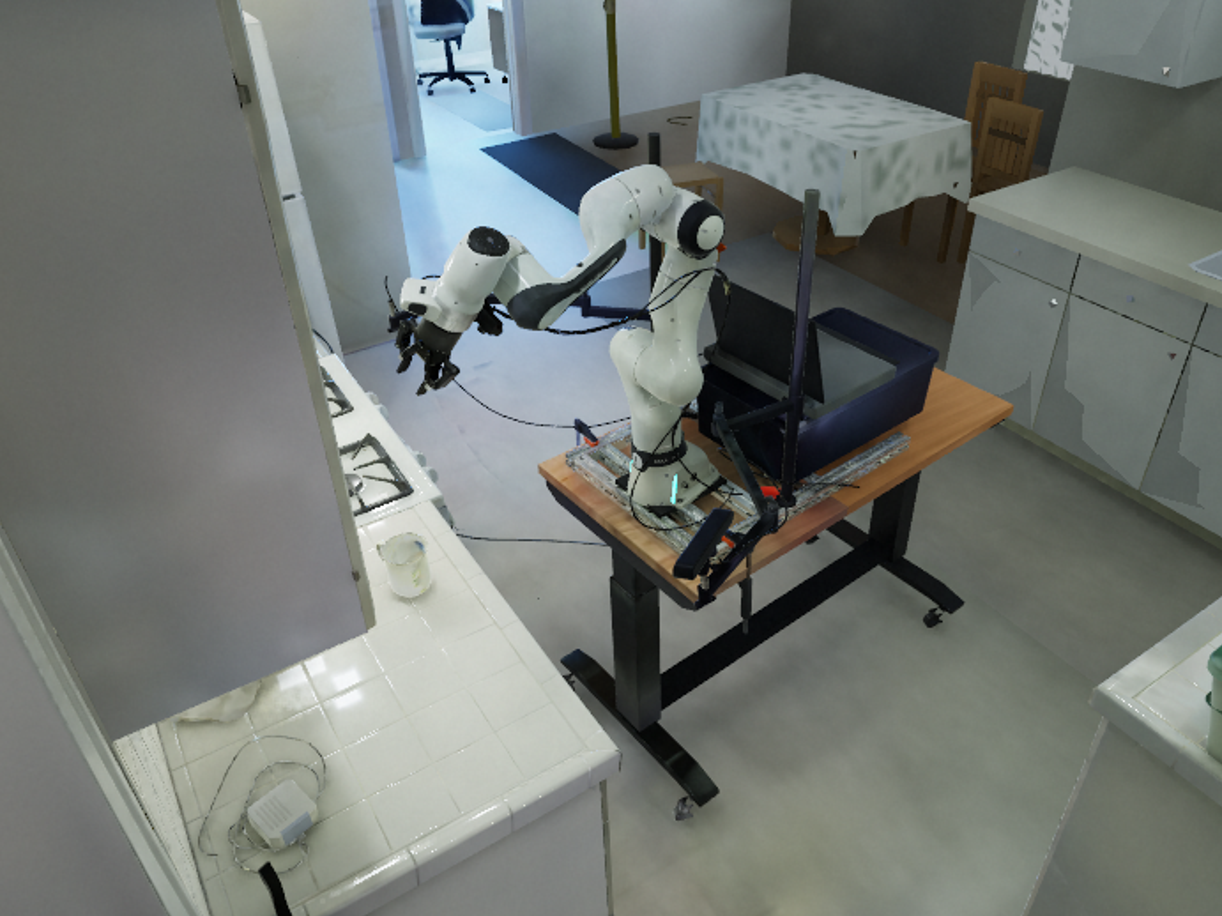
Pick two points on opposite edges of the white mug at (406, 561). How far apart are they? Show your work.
True span ≈ 12.6 cm
Endpoints: (397, 534), (418, 595)
Apparent span = sqrt((418 - 397)^2 + (595 - 534)^2) = 65 px
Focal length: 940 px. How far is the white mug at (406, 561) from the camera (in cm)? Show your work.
Distance from the camera = focal length * true span / apparent span = 940 * 12.6 / 65 = 182.2 cm
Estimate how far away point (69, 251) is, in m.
0.776
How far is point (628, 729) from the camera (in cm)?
256.6
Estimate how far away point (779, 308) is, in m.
2.015
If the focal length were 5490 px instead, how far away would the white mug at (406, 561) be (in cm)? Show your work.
Distance from the camera = focal length * true span / apparent span = 5490 * 12.6 / 65 = 1064.2 cm
